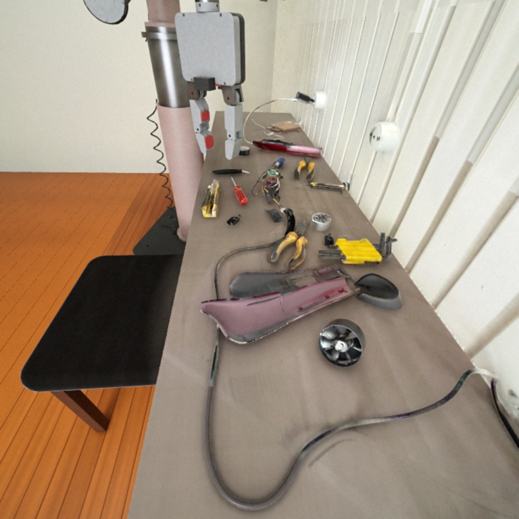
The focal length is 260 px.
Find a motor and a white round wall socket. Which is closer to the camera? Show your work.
Motor: pixel (349, 340), depth ≈ 31.9 cm
White round wall socket: pixel (379, 138), depth ≈ 50.2 cm
Comparison: 31.9 < 50.2
Closer to the camera: motor
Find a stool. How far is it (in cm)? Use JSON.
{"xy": [124, 339], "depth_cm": 66.8}
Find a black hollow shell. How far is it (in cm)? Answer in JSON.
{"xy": [378, 285], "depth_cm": 44.5}
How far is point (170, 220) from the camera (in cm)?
145.1
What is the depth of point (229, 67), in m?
0.526
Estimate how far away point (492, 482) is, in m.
0.251
